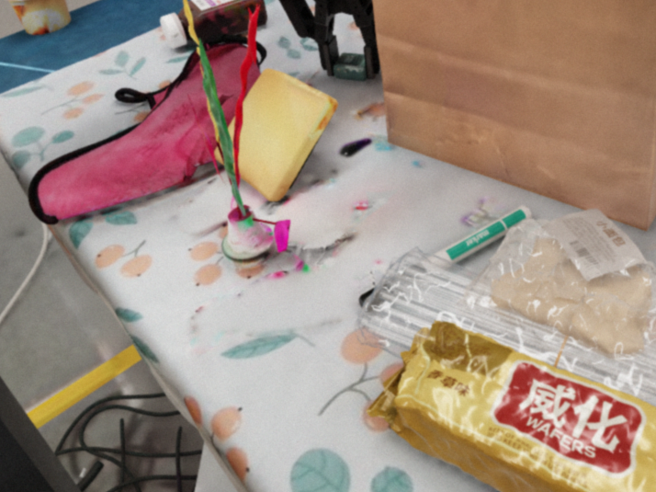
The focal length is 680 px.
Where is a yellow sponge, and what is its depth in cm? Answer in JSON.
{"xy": [277, 103], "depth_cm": 54.7}
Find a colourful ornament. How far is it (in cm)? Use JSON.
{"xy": [243, 236], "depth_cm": 48.8}
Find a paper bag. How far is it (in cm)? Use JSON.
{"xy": [554, 60], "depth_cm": 44.8}
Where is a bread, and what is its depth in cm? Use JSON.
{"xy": [582, 278], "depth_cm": 39.2}
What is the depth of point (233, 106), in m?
0.59
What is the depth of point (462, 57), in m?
0.49
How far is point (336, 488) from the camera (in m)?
0.36
